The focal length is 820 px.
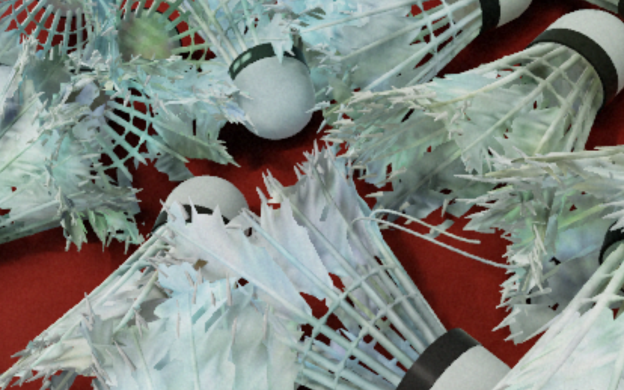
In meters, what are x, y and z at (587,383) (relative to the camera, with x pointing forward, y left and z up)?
(0.142, -0.046, -0.032)

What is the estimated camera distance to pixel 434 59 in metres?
0.241

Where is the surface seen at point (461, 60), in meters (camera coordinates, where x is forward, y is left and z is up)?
(0.260, -0.047, 0.043)

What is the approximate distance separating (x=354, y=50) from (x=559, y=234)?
0.071m

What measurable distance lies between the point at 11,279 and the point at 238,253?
117mm

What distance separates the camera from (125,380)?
0.553 feet

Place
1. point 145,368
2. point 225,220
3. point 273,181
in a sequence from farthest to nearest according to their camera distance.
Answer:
point 225,220, point 273,181, point 145,368

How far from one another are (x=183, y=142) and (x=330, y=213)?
0.321 ft

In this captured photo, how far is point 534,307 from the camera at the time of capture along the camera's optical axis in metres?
0.197

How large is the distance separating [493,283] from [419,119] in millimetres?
47

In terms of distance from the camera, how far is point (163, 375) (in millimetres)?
170

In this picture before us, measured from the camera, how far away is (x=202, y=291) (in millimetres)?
175

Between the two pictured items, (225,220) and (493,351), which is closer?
(493,351)

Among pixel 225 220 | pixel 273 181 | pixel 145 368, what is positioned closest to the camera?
pixel 145 368

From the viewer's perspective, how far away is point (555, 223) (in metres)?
0.187

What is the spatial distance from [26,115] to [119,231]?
0.048 metres

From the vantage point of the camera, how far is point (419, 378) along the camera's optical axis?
0.172 m

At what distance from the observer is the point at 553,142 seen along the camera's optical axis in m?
0.194

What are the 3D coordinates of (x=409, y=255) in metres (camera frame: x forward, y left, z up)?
(0.223, -0.026, -0.016)

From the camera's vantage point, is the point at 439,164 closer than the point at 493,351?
No

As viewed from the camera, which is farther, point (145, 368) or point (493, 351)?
point (493, 351)

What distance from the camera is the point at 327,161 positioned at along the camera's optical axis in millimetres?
201
